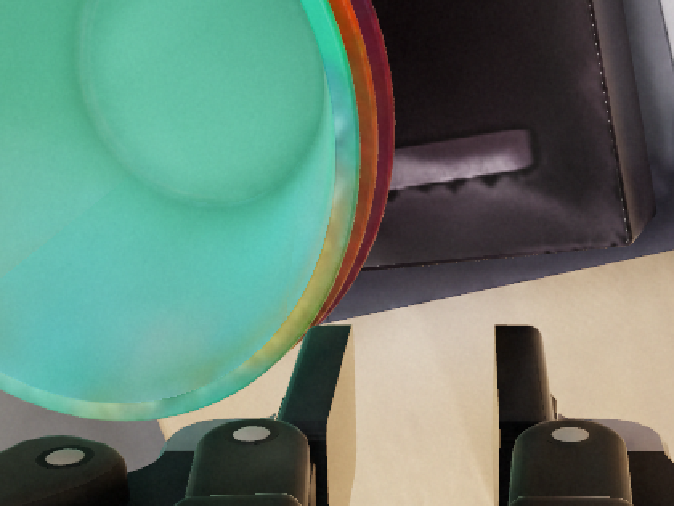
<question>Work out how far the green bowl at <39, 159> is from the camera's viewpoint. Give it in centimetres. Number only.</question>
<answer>33</answer>
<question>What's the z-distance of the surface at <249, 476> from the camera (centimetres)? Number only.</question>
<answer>14</answer>
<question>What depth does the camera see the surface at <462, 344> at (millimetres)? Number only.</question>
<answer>391</answer>
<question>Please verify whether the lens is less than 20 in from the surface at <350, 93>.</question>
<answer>Yep</answer>
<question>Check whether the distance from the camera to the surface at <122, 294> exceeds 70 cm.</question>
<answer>Nope</answer>
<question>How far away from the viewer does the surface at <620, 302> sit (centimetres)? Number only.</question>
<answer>37</answer>
